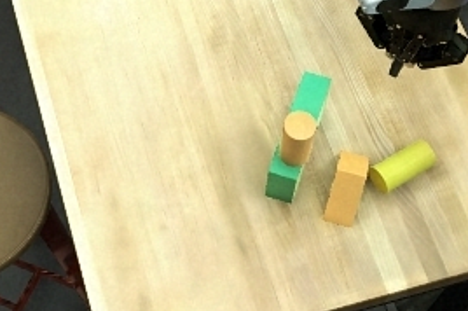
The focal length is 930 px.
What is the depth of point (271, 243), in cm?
118.9
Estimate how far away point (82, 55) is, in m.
1.325
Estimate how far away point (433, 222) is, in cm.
118.2
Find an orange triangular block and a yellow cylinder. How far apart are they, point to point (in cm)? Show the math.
Orange triangular block: pixel (348, 205), depth ≈ 117.8 cm
Yellow cylinder: pixel (381, 179), depth ≈ 117.8 cm
Offset across the image ≈ 5.4 cm
Depth offset = 117.8 − 117.8 = 0.0 cm
Distance = √(offset across the image² + depth offset²) = √(5.4² + 0.0²) = 5.4 cm
